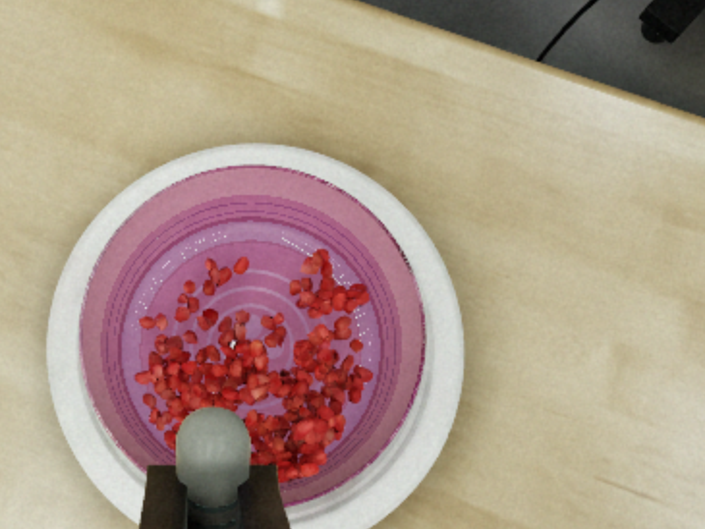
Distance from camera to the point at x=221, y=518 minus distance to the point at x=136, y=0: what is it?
-30.3 centimeters
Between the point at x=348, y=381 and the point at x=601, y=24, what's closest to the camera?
the point at x=348, y=381
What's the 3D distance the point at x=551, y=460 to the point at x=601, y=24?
114.1 centimeters
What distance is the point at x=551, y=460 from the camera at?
47.3 centimeters
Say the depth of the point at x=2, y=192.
47.4 centimeters
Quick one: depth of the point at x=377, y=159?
49.1 centimeters
